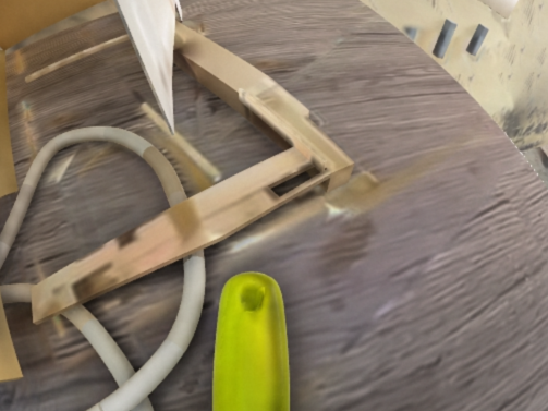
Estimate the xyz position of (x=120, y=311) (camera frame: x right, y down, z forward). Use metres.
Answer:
(-0.065, 0.044, 0.127)

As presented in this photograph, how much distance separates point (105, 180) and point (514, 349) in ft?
0.74

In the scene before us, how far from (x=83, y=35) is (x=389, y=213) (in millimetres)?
322

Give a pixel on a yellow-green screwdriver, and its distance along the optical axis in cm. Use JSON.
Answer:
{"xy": [243, 357], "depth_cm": 9.5}

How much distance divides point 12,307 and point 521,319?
0.821 ft

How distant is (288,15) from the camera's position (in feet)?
0.92

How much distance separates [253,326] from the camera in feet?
0.33

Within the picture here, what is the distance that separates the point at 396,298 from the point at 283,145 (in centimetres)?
9.4

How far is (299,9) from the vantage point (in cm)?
29.0

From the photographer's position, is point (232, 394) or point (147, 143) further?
point (147, 143)

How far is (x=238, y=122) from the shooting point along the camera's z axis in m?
0.19

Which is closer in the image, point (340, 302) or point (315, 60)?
point (340, 302)

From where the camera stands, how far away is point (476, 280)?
0.14 meters

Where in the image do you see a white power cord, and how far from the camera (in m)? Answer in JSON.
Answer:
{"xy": [171, 350], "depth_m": 0.108}

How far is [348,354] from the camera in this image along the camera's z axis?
0.398 feet

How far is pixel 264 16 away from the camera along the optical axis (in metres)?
0.28

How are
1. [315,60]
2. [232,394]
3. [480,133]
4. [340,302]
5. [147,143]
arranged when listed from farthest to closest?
[315,60] → [480,133] → [147,143] → [340,302] → [232,394]

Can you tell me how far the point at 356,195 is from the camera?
0.17m

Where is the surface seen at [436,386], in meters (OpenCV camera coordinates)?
(0.068, 0.072, 0.113)
